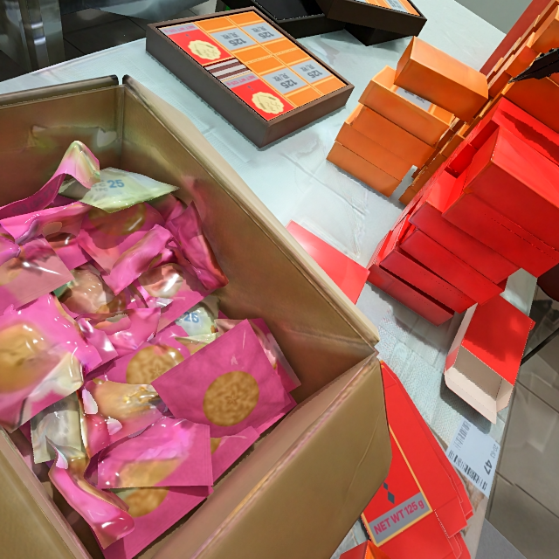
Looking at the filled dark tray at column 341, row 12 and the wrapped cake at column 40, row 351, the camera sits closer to the wrapped cake.
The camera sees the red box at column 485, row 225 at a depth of 51.3 centimetres.
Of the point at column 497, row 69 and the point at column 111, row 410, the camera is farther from the point at column 497, row 69.
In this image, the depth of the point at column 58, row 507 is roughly 37.8 centimetres.
